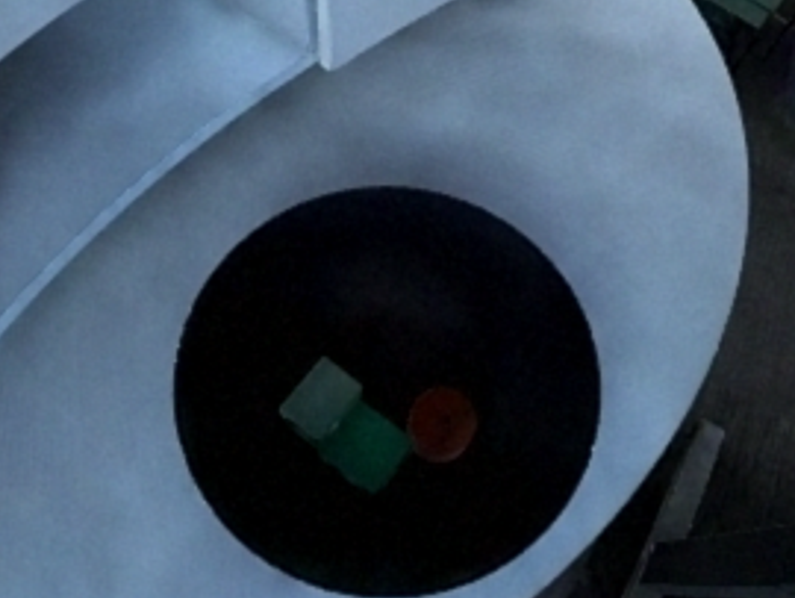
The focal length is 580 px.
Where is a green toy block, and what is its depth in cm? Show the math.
Location: (369, 449)
Edges: (344, 476), (388, 421)
Span in pixels = √((388 - 344)² + (476 - 421)²) = 70 px
Actual span ≈ 3.1 cm
Distance = focal length × actual span / span in pixels = 580 × 3.1 / 70 = 25.7 cm
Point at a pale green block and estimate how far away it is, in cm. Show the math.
Location: (334, 384)
Edges: (295, 432), (346, 371)
Span in pixels = √((346 - 295)² + (432 - 371)²) = 80 px
Actual span ≈ 3.5 cm
Distance = focal length × actual span / span in pixels = 580 × 3.5 / 80 = 25.4 cm
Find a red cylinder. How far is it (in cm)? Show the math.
Location: (451, 428)
Edges: (416, 400), (464, 448)
Span in pixels = √((464 - 416)² + (448 - 400)²) = 68 px
Actual span ≈ 3.0 cm
Distance = focal length × actual span / span in pixels = 580 × 3.0 / 68 = 25.6 cm
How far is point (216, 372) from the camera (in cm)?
23.5
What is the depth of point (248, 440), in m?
0.247
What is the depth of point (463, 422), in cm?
25.5
